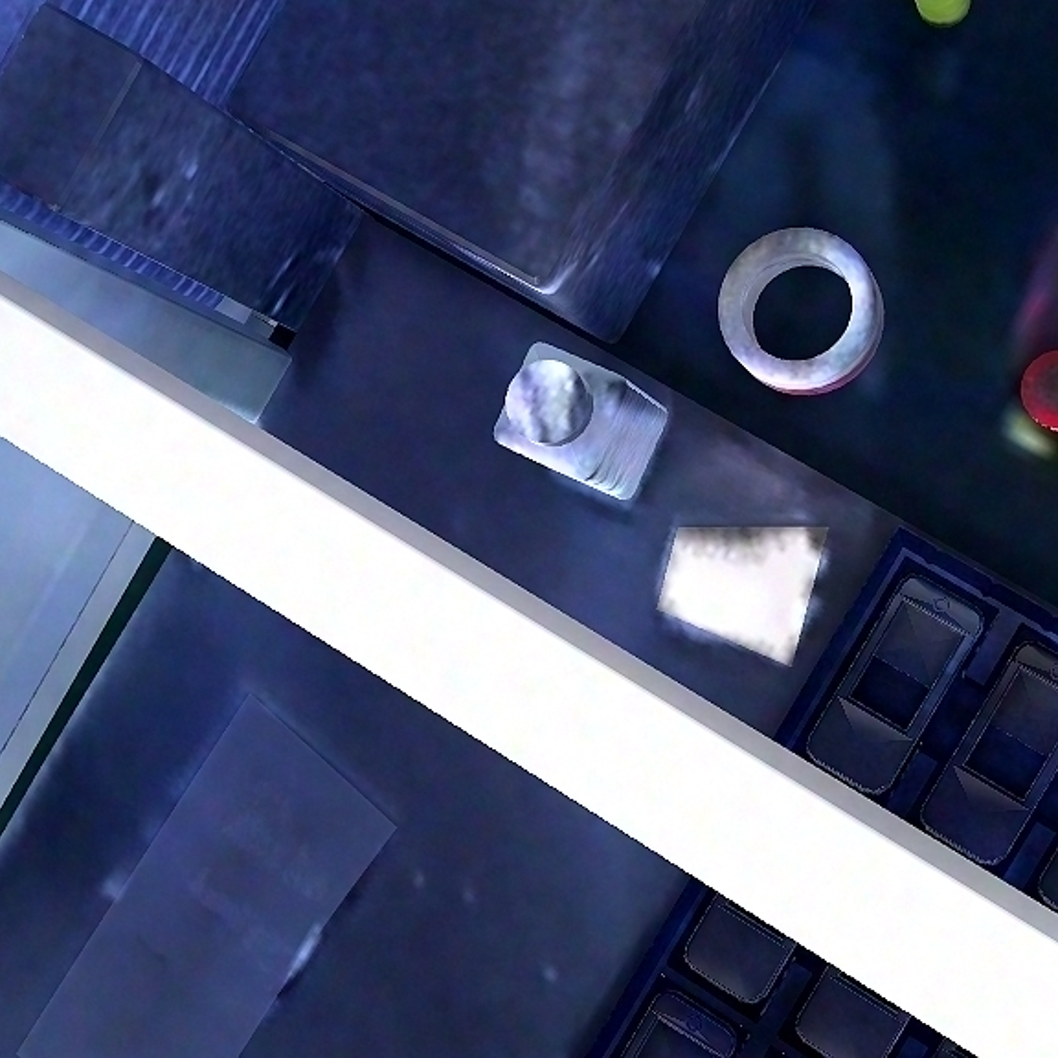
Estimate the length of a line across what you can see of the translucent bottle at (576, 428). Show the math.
Physical size ≈ 5.5 cm
Edge pixels: (557, 471), (604, 367)
Apparent size = √((604 - 557)² + (471 - 367)²) = 114 px
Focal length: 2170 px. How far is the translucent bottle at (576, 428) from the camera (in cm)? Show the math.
Distance = focal length · physical size / apparent size = 2170 · 5.5 / 114 = 104.7 cm
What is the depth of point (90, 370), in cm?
70.8
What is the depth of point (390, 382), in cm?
117.7
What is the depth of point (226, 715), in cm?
118.2
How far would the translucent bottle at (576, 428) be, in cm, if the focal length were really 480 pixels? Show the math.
Distance = focal length · physical size / apparent size = 480 · 5.5 / 114 = 23.2 cm
